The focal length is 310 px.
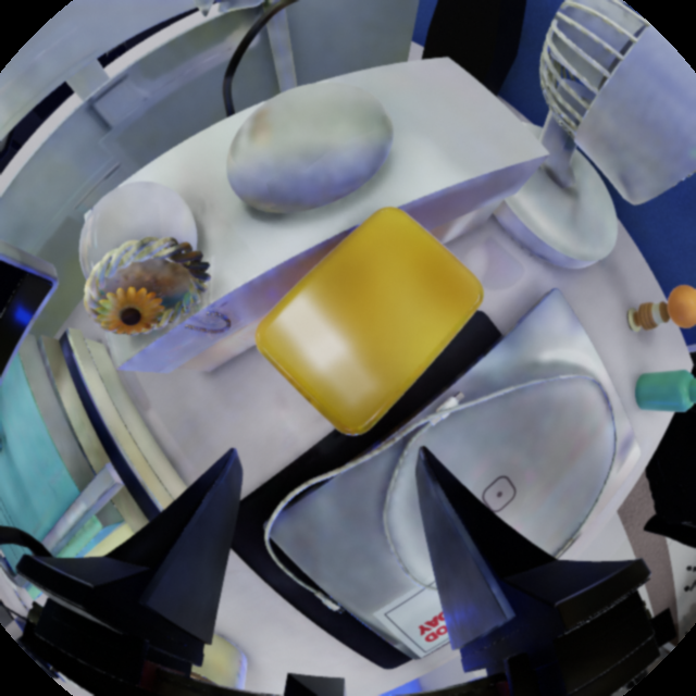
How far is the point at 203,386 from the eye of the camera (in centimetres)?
24.3

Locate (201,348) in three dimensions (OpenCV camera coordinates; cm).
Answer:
(-9.1, 0.0, 17.5)

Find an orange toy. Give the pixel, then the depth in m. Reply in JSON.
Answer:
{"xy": [686, 319], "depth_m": 0.165}

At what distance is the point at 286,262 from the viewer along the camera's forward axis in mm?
134

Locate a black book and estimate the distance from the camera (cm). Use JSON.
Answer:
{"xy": [76, 347], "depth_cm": 20.0}

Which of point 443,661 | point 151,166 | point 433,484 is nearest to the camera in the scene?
point 433,484

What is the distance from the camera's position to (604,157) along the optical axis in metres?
0.127

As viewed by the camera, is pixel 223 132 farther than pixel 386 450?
No

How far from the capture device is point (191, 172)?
13.7 cm

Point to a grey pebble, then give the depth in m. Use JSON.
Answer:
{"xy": [297, 151], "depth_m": 0.101}

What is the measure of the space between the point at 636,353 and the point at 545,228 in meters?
0.204

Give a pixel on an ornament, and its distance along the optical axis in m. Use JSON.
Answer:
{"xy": [135, 264], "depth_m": 0.092}

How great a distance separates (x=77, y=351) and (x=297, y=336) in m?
0.238

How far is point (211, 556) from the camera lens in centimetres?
7.2

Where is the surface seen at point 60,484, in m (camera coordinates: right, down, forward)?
(-0.212, 0.101, 0.138)

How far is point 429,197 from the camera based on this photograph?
14.0 centimetres

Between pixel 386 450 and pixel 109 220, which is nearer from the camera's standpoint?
pixel 109 220

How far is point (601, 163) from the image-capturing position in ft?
0.449

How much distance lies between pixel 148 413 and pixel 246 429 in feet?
0.334

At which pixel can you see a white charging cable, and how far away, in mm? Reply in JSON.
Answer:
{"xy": [331, 603], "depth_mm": 212}

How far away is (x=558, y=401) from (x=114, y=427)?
378 mm

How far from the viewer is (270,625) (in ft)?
0.708
